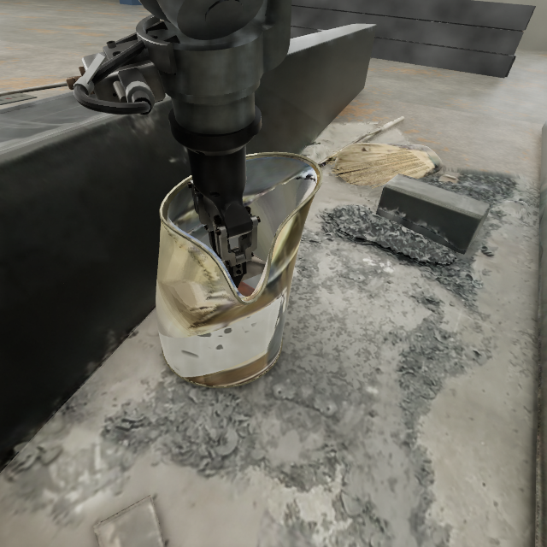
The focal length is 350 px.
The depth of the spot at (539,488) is 349 millimeters.
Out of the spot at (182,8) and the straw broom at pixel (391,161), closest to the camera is the spot at (182,8).
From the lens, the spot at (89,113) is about 350 millimeters away.
